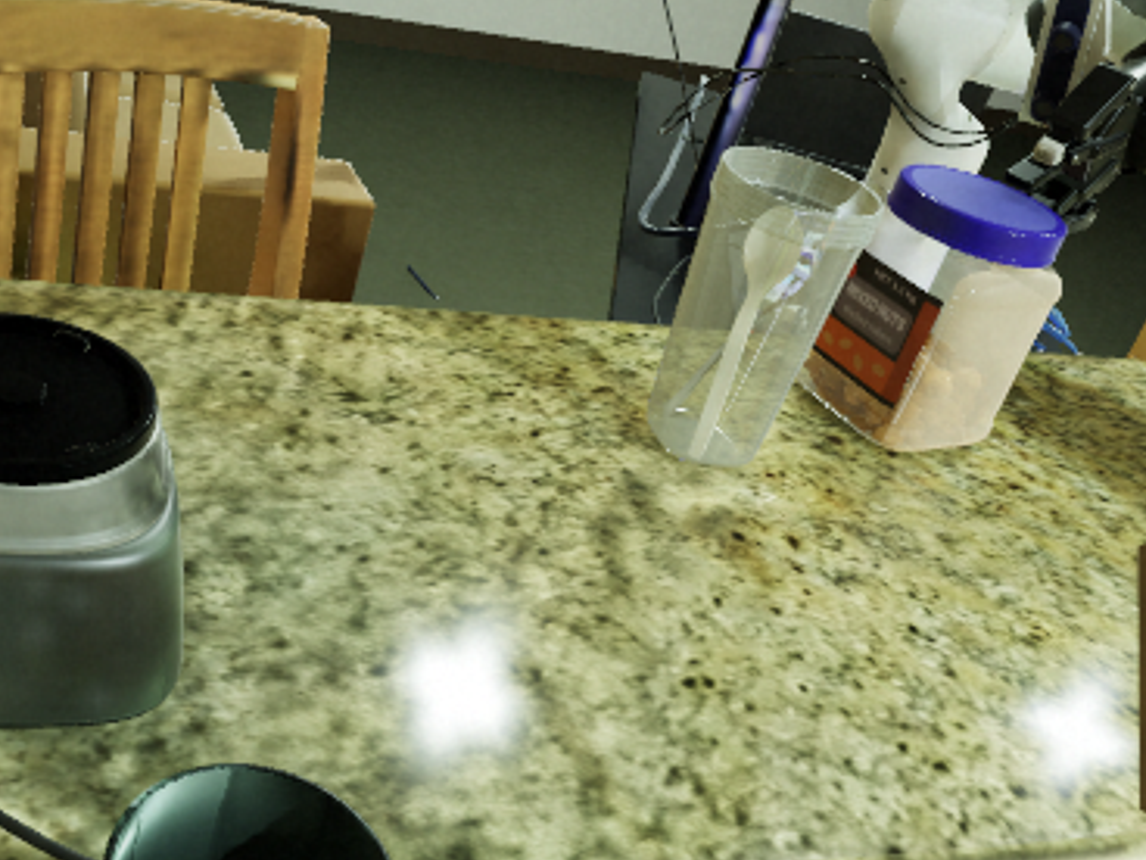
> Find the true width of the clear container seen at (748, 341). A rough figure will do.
Close to 3 inches.
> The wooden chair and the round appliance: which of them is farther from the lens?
The wooden chair is more distant.
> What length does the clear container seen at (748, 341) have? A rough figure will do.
Roughly 8 inches.
